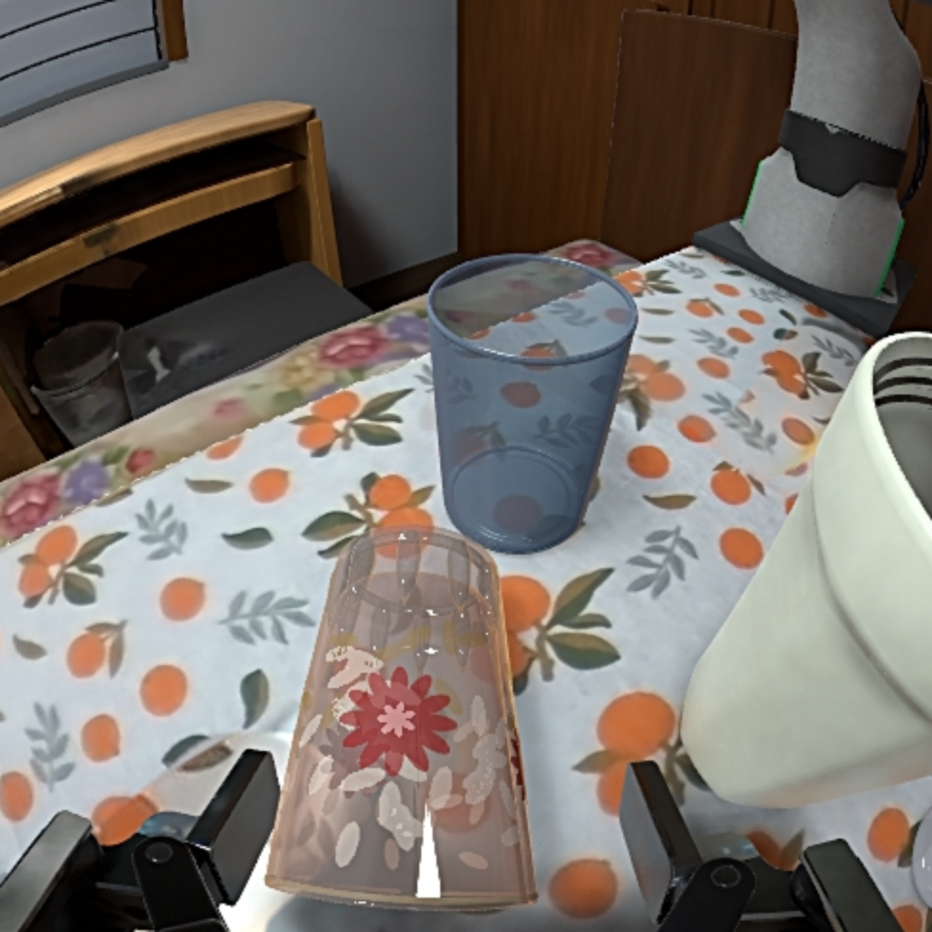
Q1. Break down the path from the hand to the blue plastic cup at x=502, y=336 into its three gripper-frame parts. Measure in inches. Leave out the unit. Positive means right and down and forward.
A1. [0.7, -4.7, 3.8]

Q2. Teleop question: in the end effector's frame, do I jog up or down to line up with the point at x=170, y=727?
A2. down

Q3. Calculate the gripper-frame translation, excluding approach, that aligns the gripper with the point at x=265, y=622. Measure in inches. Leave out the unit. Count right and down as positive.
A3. [-2.9, -0.4]

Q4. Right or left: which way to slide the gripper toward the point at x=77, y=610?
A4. left

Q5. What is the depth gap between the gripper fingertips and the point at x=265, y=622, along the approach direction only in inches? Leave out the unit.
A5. 2.4

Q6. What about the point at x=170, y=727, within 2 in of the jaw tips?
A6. No.

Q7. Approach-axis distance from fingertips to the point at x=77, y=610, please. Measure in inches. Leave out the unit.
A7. 2.1

